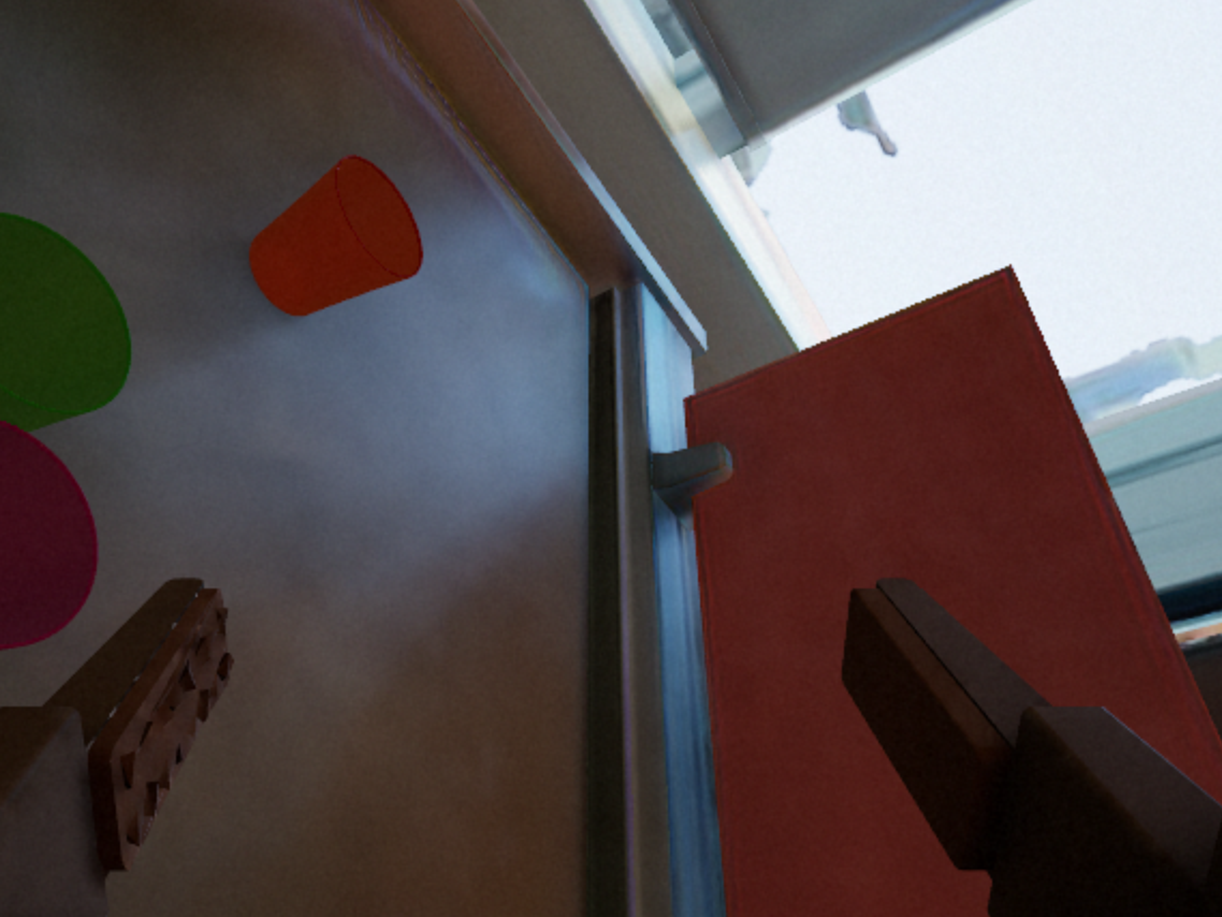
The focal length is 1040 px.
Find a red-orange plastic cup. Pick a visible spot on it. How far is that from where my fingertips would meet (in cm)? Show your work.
Where the fingertips would meet: pixel (539, 633), depth ≈ 12.2 cm
Red-orange plastic cup: pixel (366, 226), depth ≈ 65.8 cm
Ahead = object depth - fingertip depth = 65.8 - 12.2 = 53.6 cm
Right of the fingertips ≈ -9.6 cm
Down from the fingertips ≈ -18.2 cm
Distance = sqrt(ahead^2 + right^2 + down^2) = sqrt(53.6^2 + (-9.6)^2 + (-18.2)^2) = 57.4 cm
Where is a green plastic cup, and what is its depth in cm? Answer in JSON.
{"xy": [7, 308], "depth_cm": 41.8}
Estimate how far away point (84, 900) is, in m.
0.087
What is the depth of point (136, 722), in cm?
9.3
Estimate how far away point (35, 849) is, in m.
0.078
